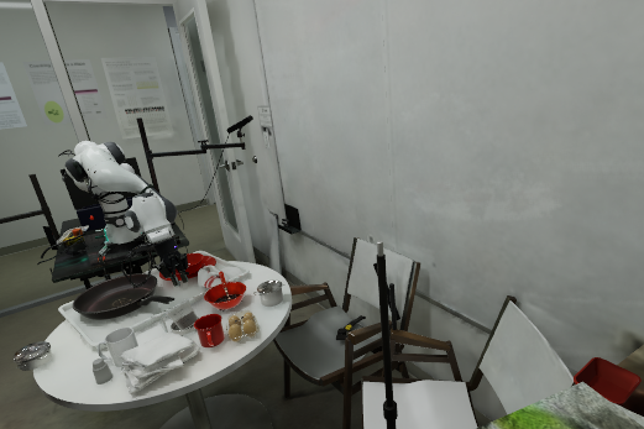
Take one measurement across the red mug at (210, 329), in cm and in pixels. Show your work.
Physical size ≈ 11.5 cm
Edges: (205, 315), (216, 345)
Size in pixels = √((216 − 205)² + (345 − 315)²) = 32 px
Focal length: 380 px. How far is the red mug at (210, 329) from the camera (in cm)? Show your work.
Distance = focal length × physical size ÷ size in pixels = 380 × 11.5 ÷ 32 = 136.6 cm
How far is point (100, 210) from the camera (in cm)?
231.3
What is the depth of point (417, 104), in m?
1.496
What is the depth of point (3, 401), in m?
2.140
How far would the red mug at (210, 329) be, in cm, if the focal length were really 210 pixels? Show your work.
Distance = focal length × physical size ÷ size in pixels = 210 × 11.5 ÷ 32 = 75.5 cm
